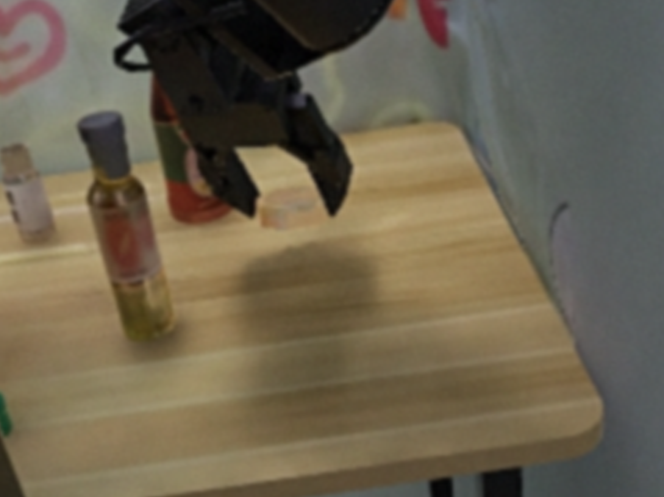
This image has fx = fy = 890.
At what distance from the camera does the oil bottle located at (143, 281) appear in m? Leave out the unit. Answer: 0.692
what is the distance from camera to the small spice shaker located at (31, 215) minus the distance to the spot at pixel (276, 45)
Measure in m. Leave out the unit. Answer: 0.304
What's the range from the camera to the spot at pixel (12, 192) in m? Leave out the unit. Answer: 0.864
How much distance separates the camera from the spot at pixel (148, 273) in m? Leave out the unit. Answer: 0.692
